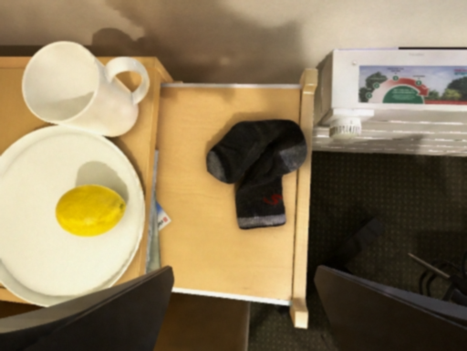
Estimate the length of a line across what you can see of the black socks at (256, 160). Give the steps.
Physical size ≈ 16.1 cm
Edge pixels: (254, 120), (261, 227)
Size in the image = √((261 - 254)² + (227 - 120)²) = 107 px
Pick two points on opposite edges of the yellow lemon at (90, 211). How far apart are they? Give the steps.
Physical size ≈ 6.6 cm
Edge pixels: (90, 184), (90, 236)
Size in the image = 236 - 184 = 52 px
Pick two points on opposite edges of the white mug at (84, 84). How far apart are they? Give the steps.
Physical size ≈ 8.4 cm
Edge pixels: (73, 127), (93, 54)
Size in the image = √((93 - 73)² + (127 - 54)²) = 76 px
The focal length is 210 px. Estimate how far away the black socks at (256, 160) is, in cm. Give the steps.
Distance from the camera = focal length × physical size / size in the image = 210 × 16.1 / 107 = 31.6 cm
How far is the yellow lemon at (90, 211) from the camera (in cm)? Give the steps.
Distance from the camera = focal length × physical size / size in the image = 210 × 6.6 / 52 = 26.7 cm
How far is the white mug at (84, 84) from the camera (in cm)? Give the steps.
Distance from the camera = focal length × physical size / size in the image = 210 × 8.4 / 76 = 23.2 cm
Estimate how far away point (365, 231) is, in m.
0.892
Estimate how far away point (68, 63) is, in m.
0.261
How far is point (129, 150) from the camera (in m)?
0.325
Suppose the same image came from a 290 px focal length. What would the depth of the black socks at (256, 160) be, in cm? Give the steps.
Distance from the camera = focal length × physical size / size in the image = 290 × 16.1 / 107 = 43.6 cm
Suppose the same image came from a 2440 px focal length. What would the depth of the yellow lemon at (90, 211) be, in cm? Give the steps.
Distance from the camera = focal length × physical size / size in the image = 2440 × 6.6 / 52 = 309.7 cm
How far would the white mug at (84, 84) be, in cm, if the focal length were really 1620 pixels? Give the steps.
Distance from the camera = focal length × physical size / size in the image = 1620 × 8.4 / 76 = 179.1 cm
